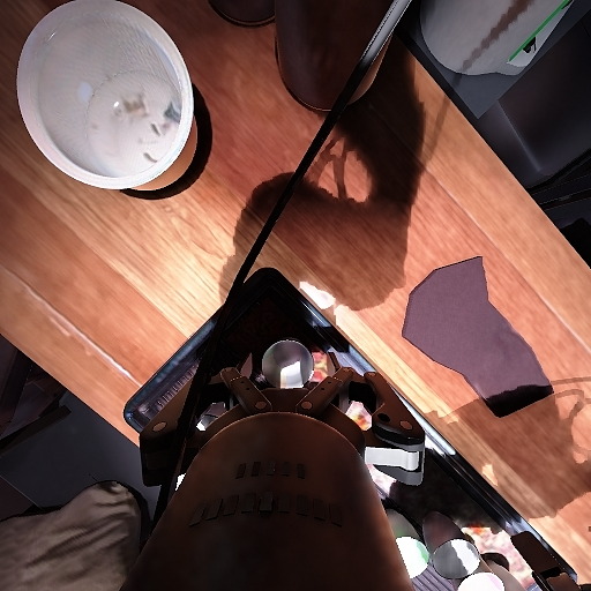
Q: If I'm looking through this camera, how far away is point (x=45, y=321), in cm?
A: 25.7 cm
Q: 50 cm: is the small white tea cup at pixel (x=446, y=547) farther than that from the camera? Answer yes or no.
A: no
Q: how far away is the round bowl at pixel (x=83, y=65) from the dark cloth at pixel (x=462, y=342)
Answer in cm.
A: 58.0 cm
Q: Depth of the dark cloth at pixel (x=462, y=342) from the viewer, in cm?
A: 25.9 cm
Q: How far away from the viewer does the round bowl at pixel (x=83, y=65) sit, in cm?
A: 18.9 cm
Q: Checking: how far is point (x=543, y=109) from my camera right now, in cm?
A: 43.1 cm
